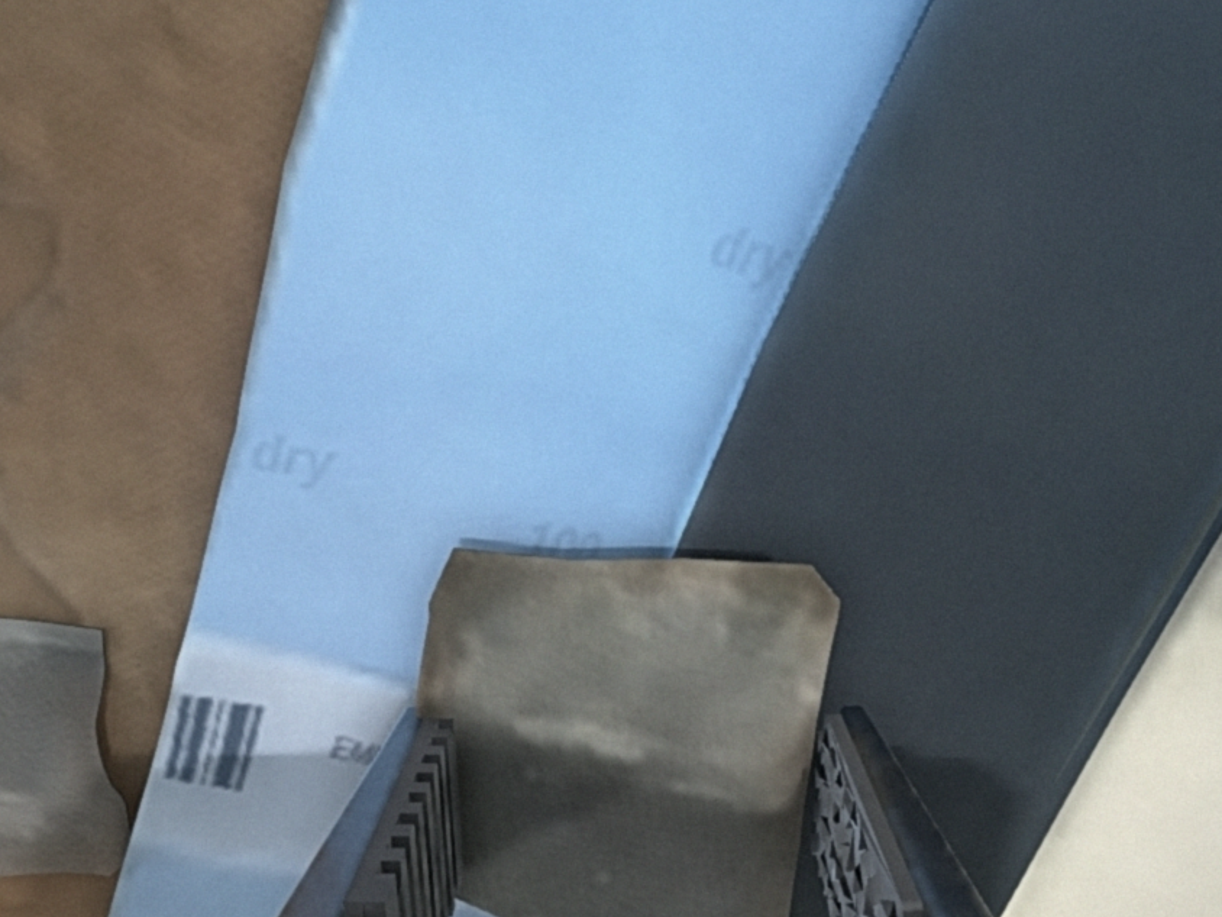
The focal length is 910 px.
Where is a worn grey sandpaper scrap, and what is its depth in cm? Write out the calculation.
Location: (666, 843)
Edge pixels: (456, 752), (807, 786)
Apparent size = √((807 − 456)² + (786 − 752)²) = 353 px
Actual size ≈ 4.7 cm
Depth = focal length × actual size ÷ apparent size = 910 × 4.7 ÷ 353 = 12.1 cm
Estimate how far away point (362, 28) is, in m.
0.111
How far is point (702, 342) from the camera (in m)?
0.130
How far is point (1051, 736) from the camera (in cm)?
14.9
